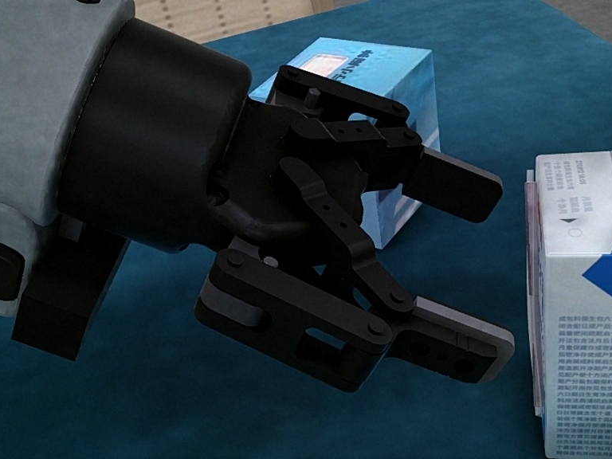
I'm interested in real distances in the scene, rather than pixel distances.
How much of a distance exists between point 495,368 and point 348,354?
58 mm

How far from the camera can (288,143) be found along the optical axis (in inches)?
12.89

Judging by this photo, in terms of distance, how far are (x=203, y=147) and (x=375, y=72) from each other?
195 millimetres

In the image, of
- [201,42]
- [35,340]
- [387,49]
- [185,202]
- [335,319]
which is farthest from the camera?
[201,42]

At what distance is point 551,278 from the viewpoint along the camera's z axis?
0.298 m

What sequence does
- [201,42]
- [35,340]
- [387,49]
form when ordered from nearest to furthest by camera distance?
1. [35,340]
2. [387,49]
3. [201,42]

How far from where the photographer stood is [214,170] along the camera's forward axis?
0.300 m

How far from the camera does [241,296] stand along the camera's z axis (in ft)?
0.887

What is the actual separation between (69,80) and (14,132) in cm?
2.4

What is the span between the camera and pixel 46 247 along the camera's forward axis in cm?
34.2

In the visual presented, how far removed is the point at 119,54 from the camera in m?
0.289

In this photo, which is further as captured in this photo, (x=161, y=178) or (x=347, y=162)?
(x=347, y=162)

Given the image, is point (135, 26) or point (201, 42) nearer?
point (135, 26)

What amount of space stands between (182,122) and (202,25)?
772 mm

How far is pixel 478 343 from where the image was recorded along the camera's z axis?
29.4cm

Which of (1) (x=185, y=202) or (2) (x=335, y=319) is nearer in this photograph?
(2) (x=335, y=319)

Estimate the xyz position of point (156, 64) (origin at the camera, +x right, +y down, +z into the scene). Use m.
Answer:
(-0.049, -0.054, 0.292)

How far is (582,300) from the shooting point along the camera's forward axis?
30.1 centimetres

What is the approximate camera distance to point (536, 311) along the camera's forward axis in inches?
13.39

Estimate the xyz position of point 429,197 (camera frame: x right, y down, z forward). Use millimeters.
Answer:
(52, -14, 374)

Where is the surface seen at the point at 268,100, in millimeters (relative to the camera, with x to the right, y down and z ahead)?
(-16, -55, 375)

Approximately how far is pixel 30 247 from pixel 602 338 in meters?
0.203

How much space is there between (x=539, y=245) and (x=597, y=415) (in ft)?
0.224
